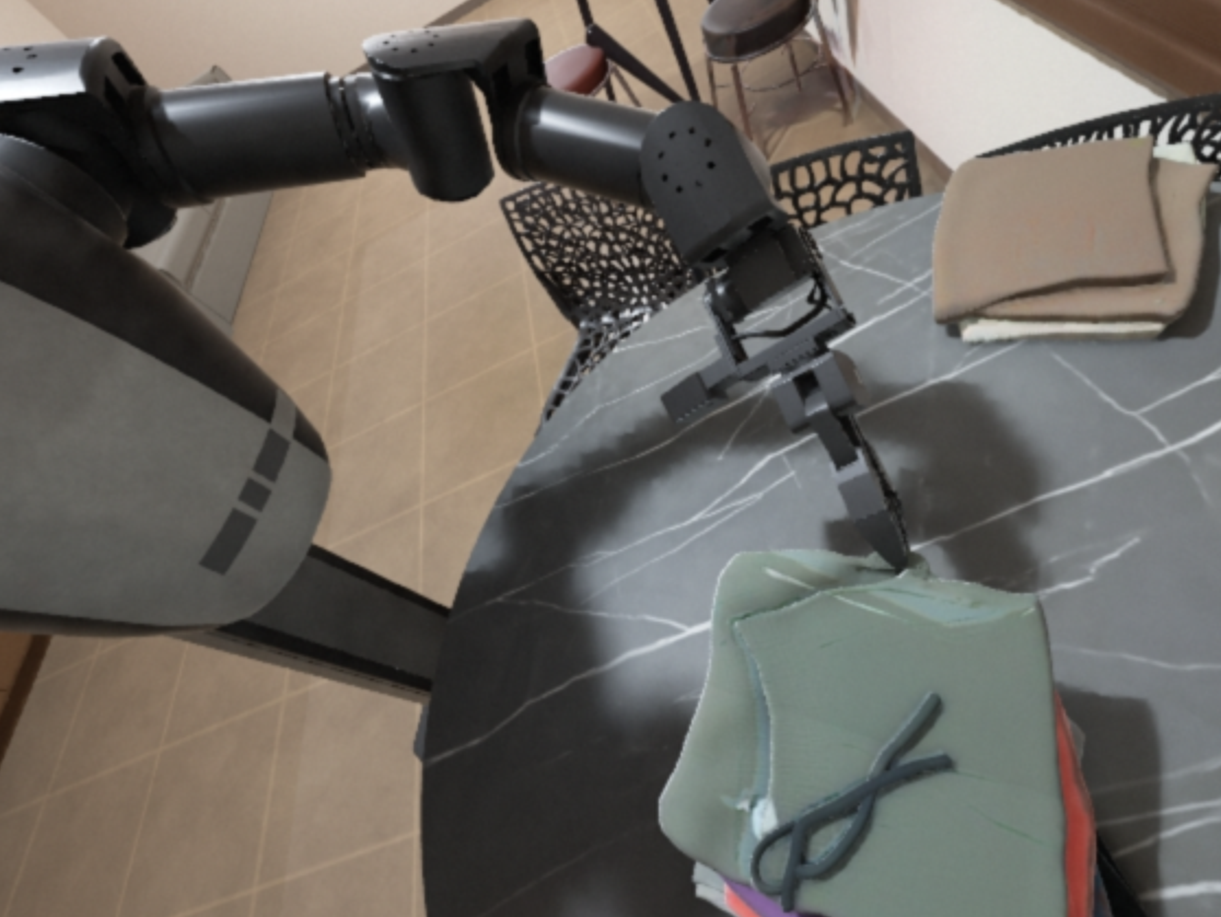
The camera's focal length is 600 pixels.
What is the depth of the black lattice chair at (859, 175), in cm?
94.7
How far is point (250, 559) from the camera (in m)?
0.518
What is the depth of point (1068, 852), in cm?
41.0
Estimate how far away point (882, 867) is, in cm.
40.2
